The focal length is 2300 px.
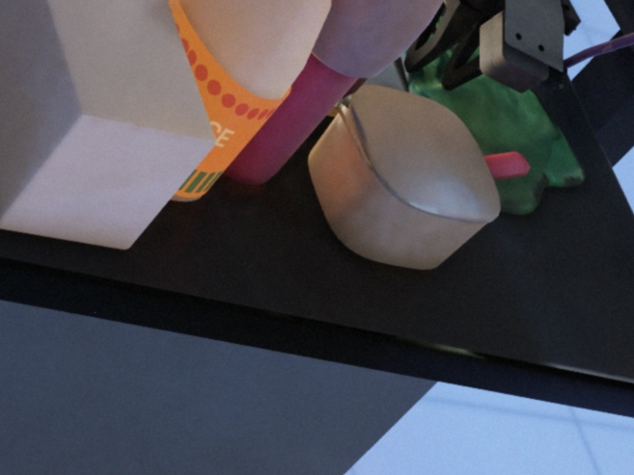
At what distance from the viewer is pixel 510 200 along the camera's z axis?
159.6 centimetres

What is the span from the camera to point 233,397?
156.8cm

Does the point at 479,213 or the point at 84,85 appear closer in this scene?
the point at 84,85

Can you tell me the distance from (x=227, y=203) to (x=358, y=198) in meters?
0.083

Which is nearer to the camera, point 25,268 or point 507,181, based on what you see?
point 25,268

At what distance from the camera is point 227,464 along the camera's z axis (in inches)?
64.52

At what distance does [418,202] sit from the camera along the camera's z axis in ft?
4.664

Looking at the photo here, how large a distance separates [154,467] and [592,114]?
540mm

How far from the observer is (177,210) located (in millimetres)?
1382

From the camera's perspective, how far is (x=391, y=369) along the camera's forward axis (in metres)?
1.450

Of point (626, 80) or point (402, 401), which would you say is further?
point (626, 80)

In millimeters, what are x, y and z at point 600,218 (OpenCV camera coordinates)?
(205, -14, 1661)

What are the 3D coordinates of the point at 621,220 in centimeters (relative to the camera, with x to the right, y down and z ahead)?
(22.2, -1.3, 167.6)

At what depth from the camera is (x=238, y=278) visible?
1374 mm

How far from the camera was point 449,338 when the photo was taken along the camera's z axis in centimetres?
145.9

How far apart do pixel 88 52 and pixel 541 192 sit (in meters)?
0.473

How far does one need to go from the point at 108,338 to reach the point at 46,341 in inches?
1.62

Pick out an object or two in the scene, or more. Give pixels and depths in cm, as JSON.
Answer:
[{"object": "pink handle", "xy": [514, 163], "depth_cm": 151.2}, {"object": "beige lidded container", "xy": [370, 226], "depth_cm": 143.7}]
